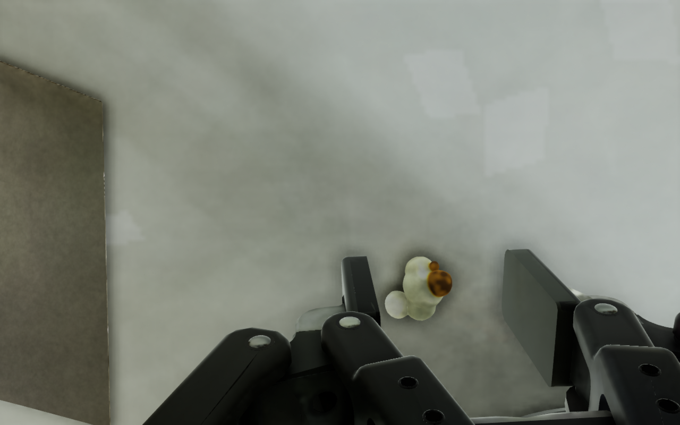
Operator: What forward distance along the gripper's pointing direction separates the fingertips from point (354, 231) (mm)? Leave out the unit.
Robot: 14
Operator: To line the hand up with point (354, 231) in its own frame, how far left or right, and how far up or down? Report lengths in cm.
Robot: left 2.2; up 1.1
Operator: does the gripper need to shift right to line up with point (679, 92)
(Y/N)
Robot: Y
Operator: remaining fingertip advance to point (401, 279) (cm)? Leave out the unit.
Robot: 1.4
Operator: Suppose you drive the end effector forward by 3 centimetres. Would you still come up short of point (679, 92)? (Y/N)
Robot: N
